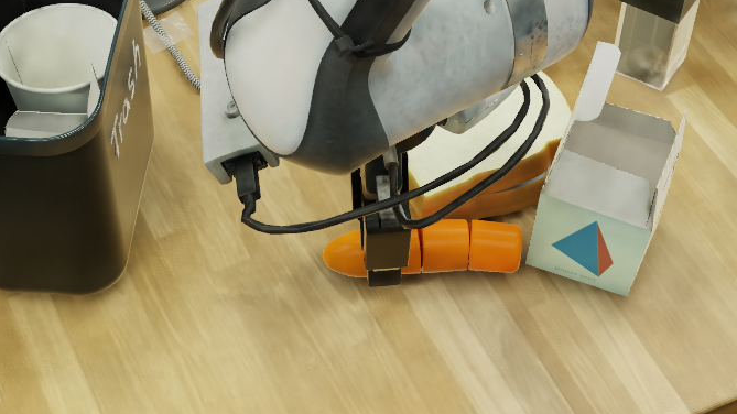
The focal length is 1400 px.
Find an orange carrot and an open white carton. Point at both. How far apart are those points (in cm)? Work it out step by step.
Orange carrot: at (453, 250), depth ~ 92.5 cm
Open white carton: at (587, 221), depth ~ 89.2 cm
Offset in the image plane ~ 8.4 cm
Depth offset = 92.5 - 89.2 = 3.3 cm
Straight-line distance = sqrt(offset in the image plane**2 + depth offset**2) = sqrt(8.4**2 + 3.3**2) = 9.0 cm
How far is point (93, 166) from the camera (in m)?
0.84
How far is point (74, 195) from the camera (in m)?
0.85
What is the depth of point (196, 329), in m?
0.93
